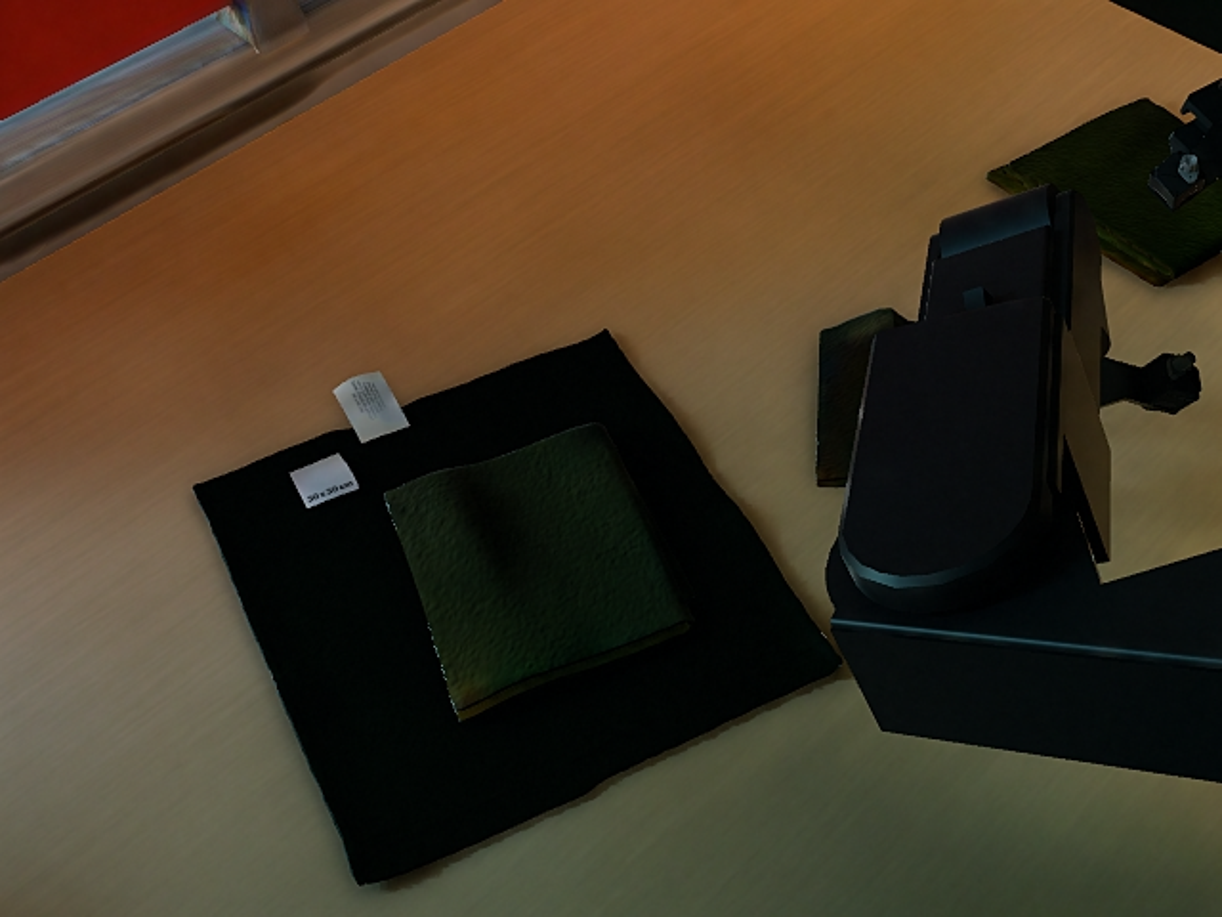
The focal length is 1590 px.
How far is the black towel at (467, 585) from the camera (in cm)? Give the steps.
Real size ≈ 30.6 cm
Opposite edges: (271, 675), (711, 476)
Apparent size = √((711 - 271)² + (675 - 476)²) = 483 px
Distance = focal length × real size / apparent size = 1590 × 30.6 / 483 = 100.7 cm
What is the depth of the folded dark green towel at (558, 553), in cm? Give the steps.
Real size ≈ 15.4 cm
Opposite edges: (423, 607), (652, 517)
Apparent size = √((652 - 423)² + (607 - 517)²) = 246 px
Distance = focal length × real size / apparent size = 1590 × 15.4 / 246 = 99.5 cm
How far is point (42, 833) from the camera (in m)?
0.878
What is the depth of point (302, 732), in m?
0.909
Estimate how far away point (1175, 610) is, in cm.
54.4
